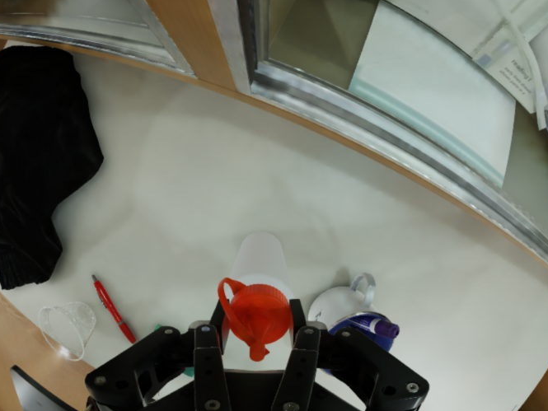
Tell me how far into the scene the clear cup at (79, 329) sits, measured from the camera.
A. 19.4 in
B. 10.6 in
B. 10.6 in

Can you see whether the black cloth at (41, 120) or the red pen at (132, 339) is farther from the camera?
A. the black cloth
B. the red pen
B. the red pen

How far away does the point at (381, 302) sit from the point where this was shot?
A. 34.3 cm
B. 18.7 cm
A. 34.3 cm

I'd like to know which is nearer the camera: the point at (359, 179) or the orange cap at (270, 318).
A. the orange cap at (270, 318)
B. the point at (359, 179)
A. the orange cap at (270, 318)

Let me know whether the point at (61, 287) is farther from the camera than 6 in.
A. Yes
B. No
A. Yes

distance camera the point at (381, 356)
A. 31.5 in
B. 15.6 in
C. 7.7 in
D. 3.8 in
D. 3.8 in

